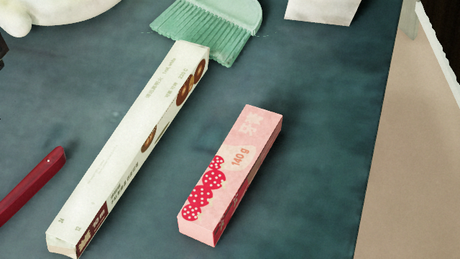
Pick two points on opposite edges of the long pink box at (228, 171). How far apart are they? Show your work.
Real size ≈ 5.4 cm
Opposite edges: (211, 162), (250, 184)
Apparent size = sqrt((250 - 211)^2 + (184 - 162)^2) = 45 px
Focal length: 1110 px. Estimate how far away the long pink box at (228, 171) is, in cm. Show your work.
Depth = focal length * real size / apparent size = 1110 * 5.4 / 45 = 133.2 cm
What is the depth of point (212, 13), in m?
1.465
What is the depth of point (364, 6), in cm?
147.3
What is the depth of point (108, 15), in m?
1.482
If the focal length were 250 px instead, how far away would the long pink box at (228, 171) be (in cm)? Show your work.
Depth = focal length * real size / apparent size = 250 * 5.4 / 45 = 30.0 cm
